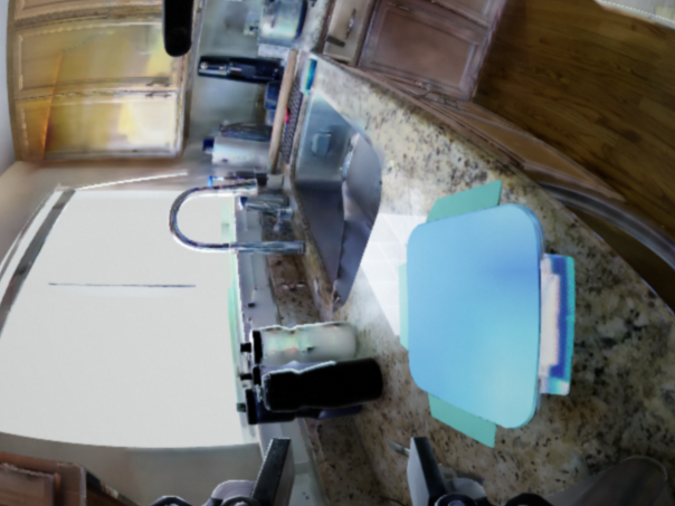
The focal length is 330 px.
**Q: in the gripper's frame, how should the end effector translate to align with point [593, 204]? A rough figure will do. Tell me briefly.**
Shift 11 in right and 5 in up.

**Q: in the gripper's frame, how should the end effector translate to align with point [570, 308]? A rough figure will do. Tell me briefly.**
Shift 5 in right and 2 in up.

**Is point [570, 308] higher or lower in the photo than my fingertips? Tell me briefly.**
Point [570, 308] is higher in the photo.

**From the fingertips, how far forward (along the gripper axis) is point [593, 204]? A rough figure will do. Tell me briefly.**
7 in ahead.

